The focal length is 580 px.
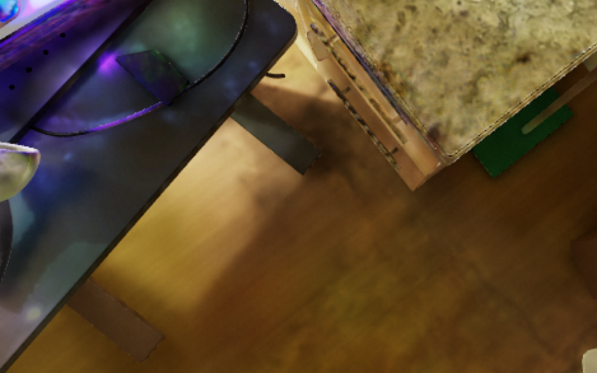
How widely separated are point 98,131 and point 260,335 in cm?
81.0

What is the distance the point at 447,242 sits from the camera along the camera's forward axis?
1.342 meters

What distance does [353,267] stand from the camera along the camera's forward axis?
4.495 feet

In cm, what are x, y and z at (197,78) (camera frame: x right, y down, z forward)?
(-10.4, -12.1, 68.8)

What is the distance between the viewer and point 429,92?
0.534 metres

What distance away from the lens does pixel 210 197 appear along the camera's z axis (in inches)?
56.28

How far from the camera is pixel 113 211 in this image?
0.688m

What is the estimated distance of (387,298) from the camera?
1353mm

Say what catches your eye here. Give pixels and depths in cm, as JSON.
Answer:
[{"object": "power adapter", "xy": [167, 87], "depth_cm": 68.4}]

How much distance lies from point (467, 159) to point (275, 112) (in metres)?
0.473

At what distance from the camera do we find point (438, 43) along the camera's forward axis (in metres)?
0.536

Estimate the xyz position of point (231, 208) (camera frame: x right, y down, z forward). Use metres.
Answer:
(-0.142, 0.050, 1.421)

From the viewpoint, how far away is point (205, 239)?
1.423 metres
